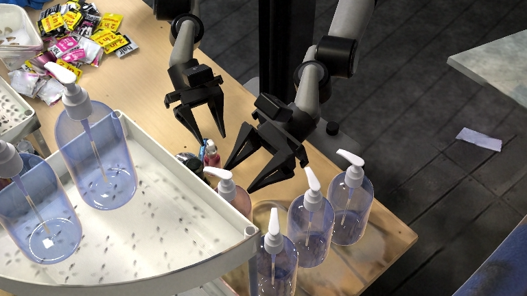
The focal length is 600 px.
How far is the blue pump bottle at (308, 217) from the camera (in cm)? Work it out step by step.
Physical size ≈ 7.1 cm
Edges: (287, 213), (334, 222)
Apparent size = √((334 − 287)² + (222 − 213)²) = 48 px
Distance = focal length × physical size ÷ apparent size = 600 × 7.1 ÷ 48 = 88.8 cm
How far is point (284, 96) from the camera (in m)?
1.667
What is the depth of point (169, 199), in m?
0.743
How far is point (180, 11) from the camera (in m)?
1.046
